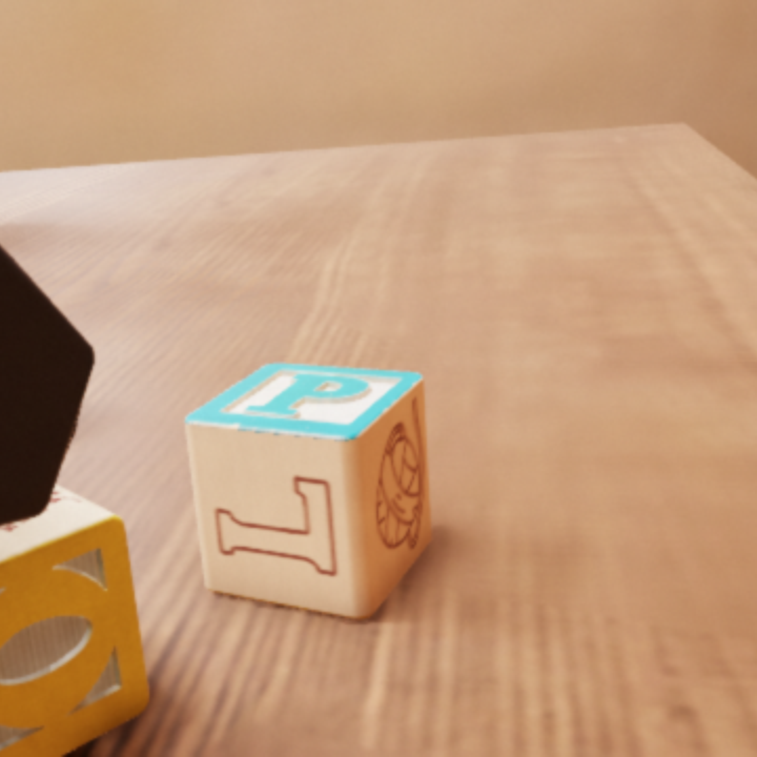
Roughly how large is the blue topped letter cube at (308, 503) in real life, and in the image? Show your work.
Real span ~ 4.1 cm
Endpoints: (308, 365), (308, 609)
Span in the image = 609 - 365 = 244 px
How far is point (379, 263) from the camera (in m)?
0.397
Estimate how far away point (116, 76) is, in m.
0.791
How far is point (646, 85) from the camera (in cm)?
72.7
